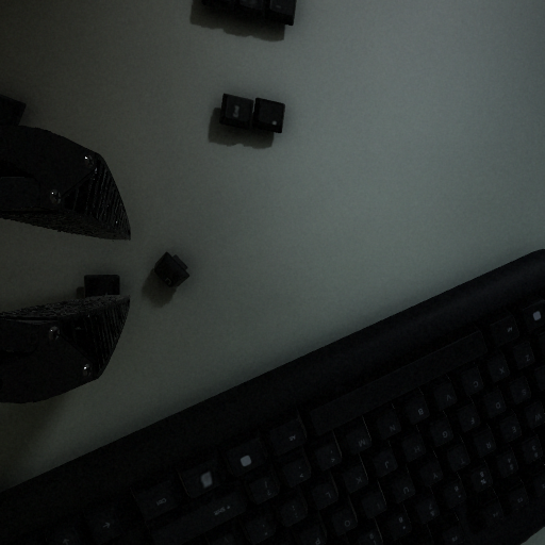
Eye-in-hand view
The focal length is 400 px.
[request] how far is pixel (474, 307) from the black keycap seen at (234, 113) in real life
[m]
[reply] about 0.182 m
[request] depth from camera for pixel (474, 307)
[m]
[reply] about 0.245 m
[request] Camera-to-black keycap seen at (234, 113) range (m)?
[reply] about 0.226 m
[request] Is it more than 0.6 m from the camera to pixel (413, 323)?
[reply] no
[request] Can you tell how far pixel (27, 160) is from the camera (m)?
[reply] about 0.113 m
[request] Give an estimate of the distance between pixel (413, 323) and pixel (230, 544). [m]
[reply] about 0.155 m
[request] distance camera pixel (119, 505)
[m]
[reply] about 0.200 m
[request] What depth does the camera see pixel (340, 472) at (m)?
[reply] about 0.220 m
